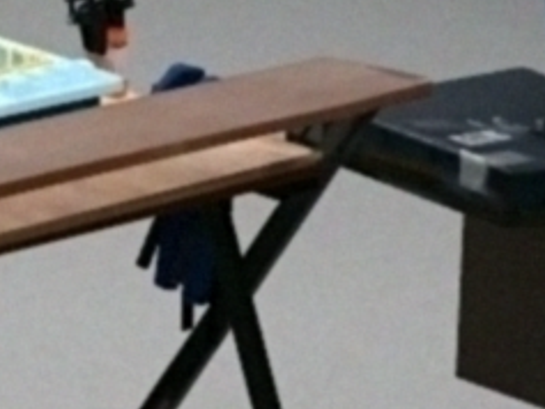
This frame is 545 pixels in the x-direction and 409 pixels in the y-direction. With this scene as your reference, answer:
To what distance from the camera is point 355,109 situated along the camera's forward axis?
13.206ft

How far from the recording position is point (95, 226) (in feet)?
13.125

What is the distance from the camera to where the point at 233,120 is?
3.945 m

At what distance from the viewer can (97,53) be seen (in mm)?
4238

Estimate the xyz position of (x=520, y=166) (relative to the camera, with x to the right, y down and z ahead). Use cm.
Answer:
(25.9, -3.9, 433.8)

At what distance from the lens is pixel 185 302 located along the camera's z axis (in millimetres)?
4403

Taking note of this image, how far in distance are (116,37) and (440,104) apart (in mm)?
483

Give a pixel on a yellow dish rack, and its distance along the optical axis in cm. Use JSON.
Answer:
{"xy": [28, 63], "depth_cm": 417.5}

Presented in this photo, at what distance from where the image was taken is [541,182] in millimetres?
4332

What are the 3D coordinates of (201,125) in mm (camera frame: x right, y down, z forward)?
(-67, -75, 3926)

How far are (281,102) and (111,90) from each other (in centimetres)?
19.5

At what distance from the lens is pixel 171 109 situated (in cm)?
397.7

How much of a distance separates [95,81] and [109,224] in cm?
17.1

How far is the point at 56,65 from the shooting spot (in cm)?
409.3
